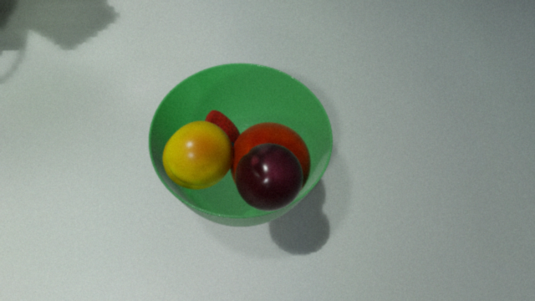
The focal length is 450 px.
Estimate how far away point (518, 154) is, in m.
0.48
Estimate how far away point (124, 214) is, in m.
0.42
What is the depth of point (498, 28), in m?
0.57
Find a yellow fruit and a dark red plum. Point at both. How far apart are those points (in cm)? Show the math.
Yellow fruit: pixel (188, 158), depth ≈ 35.4 cm
Dark red plum: pixel (269, 190), depth ≈ 32.2 cm
Gap across the image ≈ 6.7 cm
Depth gap = 35.4 − 32.2 = 3.2 cm
Distance = √(gap across the image² + depth gap²) = √(6.7² + 3.2²) = 7.4 cm
